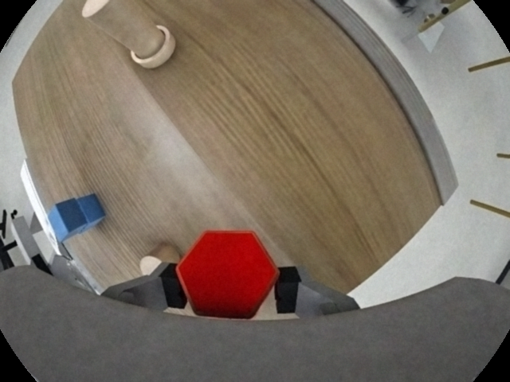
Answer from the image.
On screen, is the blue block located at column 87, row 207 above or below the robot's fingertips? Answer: The blue block located at column 87, row 207 appears above the robot's fingertips in the picture.
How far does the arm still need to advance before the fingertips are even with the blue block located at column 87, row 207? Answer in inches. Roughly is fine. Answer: The axial distance from the jaws to the blue block located at column 87, row 207 is 2 inches.
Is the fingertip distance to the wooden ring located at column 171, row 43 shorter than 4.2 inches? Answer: No.
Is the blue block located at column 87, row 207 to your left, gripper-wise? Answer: Yes.
